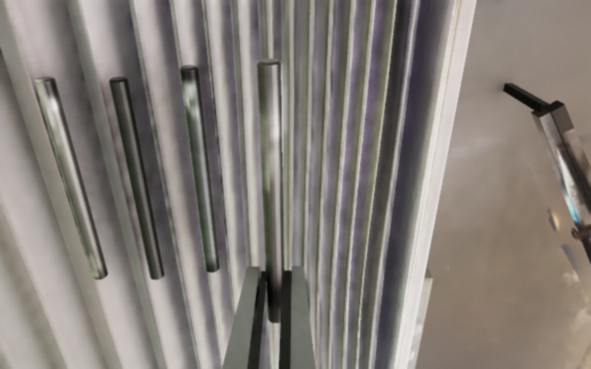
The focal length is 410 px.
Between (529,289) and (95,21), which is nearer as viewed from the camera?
(95,21)

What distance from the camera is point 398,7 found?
0.477 feet

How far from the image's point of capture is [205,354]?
0.226 m

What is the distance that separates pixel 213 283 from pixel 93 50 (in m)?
0.112

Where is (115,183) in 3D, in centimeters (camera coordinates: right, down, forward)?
(-7.6, -0.1, 17.6)

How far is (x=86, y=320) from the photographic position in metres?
0.218

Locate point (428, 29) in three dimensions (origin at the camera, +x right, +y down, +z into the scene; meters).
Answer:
(0.048, -0.056, 0.148)

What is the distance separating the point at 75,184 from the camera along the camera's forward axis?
16.0 cm

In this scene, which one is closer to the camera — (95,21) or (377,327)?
(95,21)

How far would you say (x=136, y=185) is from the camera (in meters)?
0.160

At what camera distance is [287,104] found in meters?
0.154

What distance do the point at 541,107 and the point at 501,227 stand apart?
59.3cm

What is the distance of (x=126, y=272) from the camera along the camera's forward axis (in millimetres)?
205

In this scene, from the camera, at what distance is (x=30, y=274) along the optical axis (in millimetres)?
193

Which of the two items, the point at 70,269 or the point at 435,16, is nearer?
the point at 435,16

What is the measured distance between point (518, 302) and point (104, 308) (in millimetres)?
1904

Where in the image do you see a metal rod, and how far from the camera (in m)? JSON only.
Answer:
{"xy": [267, 119], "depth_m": 0.108}

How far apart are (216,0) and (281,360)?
0.117 meters
